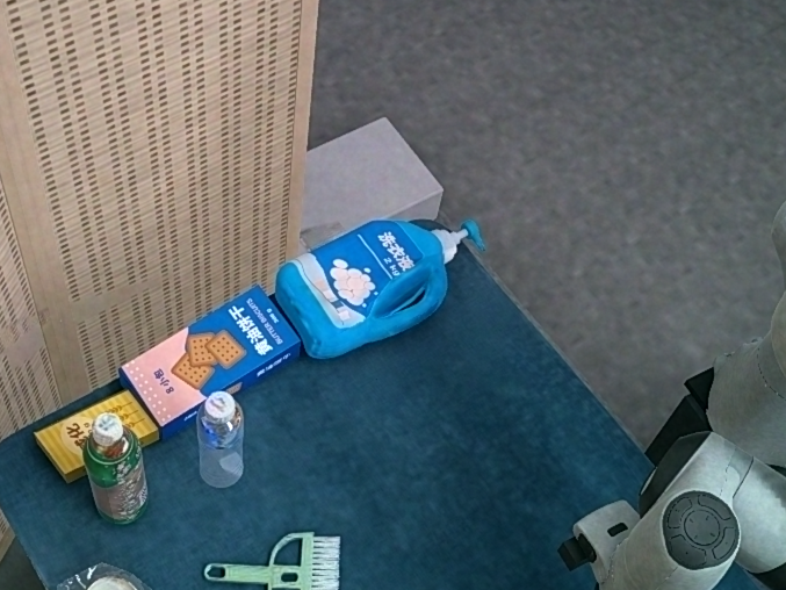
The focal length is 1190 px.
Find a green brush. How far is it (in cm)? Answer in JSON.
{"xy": [331, 551], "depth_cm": 141.8}
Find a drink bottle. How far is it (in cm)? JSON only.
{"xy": [121, 481], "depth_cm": 130.9}
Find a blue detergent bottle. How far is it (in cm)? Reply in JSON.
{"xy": [352, 292], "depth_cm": 152.7}
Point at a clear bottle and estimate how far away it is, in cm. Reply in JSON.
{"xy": [215, 473], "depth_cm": 142.2}
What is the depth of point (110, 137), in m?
1.662
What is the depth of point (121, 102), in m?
1.619
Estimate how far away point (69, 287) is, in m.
1.884
